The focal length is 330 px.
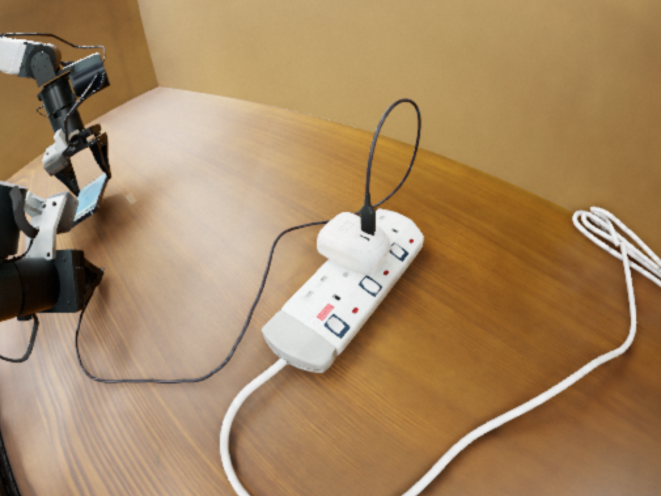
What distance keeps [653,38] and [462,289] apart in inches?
15.46

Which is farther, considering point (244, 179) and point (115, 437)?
point (244, 179)

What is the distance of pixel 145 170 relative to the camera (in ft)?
1.900

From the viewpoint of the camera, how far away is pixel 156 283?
0.372m

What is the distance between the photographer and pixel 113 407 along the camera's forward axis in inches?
10.27

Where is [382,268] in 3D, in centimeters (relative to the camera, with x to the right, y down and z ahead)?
(5.2, 2.1, 33.0)

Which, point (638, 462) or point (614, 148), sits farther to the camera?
point (614, 148)

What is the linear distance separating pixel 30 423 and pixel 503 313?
0.548 m

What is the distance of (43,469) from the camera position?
8.02 inches

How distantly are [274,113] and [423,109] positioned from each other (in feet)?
1.140

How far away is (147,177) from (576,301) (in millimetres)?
701

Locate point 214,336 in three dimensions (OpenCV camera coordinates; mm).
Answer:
(-118, 88, 316)

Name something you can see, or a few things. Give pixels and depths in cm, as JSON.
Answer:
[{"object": "phone", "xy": [94, 195], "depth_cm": 45.3}, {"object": "white charger plug", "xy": [346, 230], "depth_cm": 31.9}, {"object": "white power strip", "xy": [304, 335], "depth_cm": 28.1}]

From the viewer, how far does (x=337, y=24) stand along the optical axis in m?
0.492

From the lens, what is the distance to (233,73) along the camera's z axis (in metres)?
0.749

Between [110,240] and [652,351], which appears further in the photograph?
[110,240]

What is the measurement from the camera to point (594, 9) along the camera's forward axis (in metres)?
0.233

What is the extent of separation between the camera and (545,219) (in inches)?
15.72
